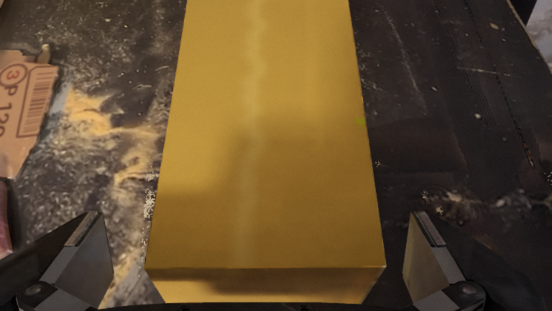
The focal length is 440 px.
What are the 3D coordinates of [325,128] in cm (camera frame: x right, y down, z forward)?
(2.0, -1.1, 18.1)

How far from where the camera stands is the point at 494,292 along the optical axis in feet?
0.38

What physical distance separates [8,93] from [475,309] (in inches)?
10.53

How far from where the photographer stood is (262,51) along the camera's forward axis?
0.676 ft

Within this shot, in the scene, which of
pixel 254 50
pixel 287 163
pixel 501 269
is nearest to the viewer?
pixel 501 269

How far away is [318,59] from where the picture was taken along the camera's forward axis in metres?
0.20

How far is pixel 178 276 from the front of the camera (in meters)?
0.16

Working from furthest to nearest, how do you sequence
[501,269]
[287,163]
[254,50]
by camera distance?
[254,50], [287,163], [501,269]

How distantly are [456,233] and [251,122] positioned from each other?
8.9 cm

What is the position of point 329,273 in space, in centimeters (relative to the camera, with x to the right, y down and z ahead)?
(1.9, 4.1, 15.5)

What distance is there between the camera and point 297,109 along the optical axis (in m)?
0.19

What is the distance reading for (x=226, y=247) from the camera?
154 millimetres

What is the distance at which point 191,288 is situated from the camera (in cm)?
16.9

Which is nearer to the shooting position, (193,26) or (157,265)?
(157,265)

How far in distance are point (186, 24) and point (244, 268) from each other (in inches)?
5.03

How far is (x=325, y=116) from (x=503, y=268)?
0.292ft

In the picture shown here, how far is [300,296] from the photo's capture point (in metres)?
0.18

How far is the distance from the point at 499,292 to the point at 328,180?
7.1 cm

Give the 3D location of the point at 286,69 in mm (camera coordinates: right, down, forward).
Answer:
(5, -39, 200)

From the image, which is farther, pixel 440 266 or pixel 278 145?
pixel 278 145

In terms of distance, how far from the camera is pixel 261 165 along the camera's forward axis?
0.564ft

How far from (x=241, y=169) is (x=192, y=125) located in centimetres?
3.0

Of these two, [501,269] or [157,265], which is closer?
[501,269]
